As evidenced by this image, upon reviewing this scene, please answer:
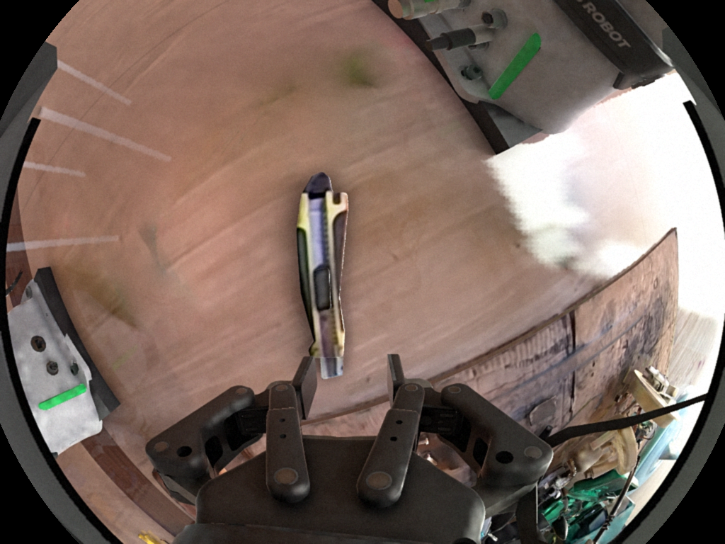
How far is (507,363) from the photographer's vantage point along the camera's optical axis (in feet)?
0.712

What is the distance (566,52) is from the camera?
9.1 cm

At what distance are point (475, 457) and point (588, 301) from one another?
244mm

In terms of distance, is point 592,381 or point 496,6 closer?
point 496,6

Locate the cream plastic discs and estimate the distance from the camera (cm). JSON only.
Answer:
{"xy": [587, 457], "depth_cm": 21.2}

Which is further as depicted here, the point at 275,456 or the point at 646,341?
the point at 646,341

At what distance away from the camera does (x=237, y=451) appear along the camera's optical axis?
9.3cm

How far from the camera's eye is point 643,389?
193 mm

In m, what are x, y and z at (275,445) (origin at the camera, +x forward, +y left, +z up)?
(0.069, 0.027, -0.054)

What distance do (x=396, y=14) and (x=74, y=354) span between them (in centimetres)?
45.2

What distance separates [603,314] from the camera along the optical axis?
0.222m

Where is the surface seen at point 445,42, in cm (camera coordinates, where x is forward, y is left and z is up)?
(12.3, -5.3, 14.6)

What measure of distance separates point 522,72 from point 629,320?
1.083 ft

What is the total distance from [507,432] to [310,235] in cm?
16.3

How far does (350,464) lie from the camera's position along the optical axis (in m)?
0.069

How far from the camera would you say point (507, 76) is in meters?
0.136

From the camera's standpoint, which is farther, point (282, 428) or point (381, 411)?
point (381, 411)

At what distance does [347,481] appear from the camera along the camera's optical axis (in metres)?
0.062

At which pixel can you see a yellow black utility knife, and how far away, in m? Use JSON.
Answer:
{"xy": [328, 246], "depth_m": 0.187}
